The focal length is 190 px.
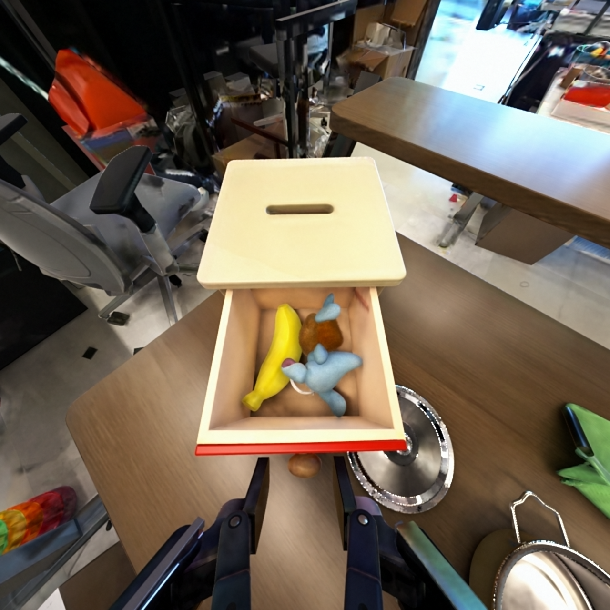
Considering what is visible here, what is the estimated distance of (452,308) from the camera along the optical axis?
0.808 feet

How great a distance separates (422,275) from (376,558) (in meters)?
0.274

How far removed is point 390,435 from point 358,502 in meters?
0.037

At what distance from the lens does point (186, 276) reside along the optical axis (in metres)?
1.104

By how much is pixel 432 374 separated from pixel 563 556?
13.9 centimetres

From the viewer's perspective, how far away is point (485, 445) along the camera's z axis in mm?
183

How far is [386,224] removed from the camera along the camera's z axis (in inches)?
6.15

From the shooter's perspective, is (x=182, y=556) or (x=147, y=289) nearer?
(x=182, y=556)

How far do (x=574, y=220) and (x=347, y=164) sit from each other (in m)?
0.182

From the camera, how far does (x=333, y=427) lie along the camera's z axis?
11.3cm

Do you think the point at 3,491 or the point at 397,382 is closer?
the point at 397,382

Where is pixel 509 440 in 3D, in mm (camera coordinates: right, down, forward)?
(194, 129, 184)

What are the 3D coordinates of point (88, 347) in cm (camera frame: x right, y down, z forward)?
(-102.9, 20.3, 92.3)

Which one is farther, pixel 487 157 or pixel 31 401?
pixel 31 401

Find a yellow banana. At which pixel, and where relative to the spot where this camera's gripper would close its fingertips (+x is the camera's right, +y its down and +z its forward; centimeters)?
[267, 376], offset (-3.1, -5.1, 3.4)

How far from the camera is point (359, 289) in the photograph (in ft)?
0.581

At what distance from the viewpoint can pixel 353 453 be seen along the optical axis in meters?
0.178

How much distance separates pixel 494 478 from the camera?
0.565ft
